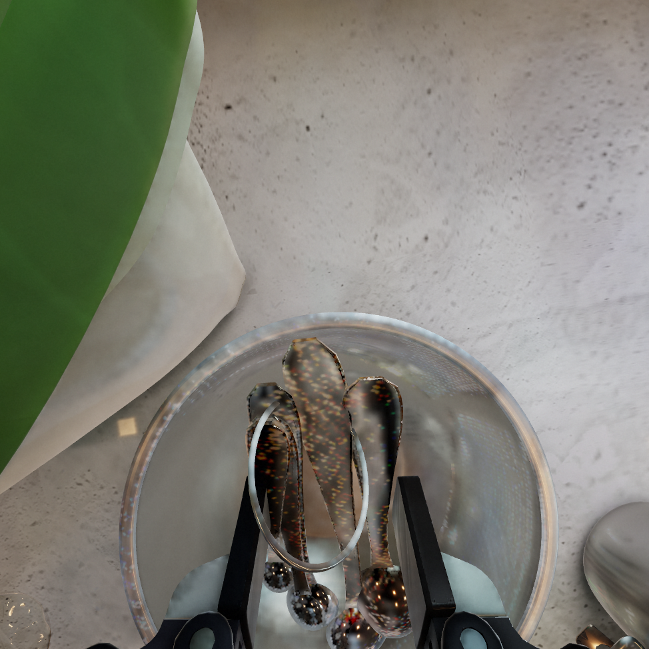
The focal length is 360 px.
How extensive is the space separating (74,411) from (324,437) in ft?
0.224

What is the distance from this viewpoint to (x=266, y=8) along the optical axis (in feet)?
0.799

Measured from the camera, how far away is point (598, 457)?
9.37 inches

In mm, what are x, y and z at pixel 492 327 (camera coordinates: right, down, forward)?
(112, 2, 240)

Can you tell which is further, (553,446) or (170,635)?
(553,446)

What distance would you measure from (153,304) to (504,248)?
228mm

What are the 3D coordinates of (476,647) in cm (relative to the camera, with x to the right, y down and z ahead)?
(3.1, 6.5, 7.2)

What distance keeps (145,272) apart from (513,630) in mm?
111

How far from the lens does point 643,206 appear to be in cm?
24.2

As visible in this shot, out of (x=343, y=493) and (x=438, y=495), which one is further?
(x=438, y=495)

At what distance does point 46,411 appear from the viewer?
7.8 centimetres

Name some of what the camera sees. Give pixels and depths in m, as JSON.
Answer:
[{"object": "metal measuring spoons", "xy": [305, 406], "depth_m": 0.096}]

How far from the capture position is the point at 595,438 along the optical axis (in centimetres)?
23.8

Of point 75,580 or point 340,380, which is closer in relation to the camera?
point 340,380

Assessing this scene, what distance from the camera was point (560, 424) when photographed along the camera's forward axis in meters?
0.238

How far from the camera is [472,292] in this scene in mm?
240

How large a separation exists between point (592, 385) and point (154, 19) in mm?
290

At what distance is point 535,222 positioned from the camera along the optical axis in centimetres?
24.1
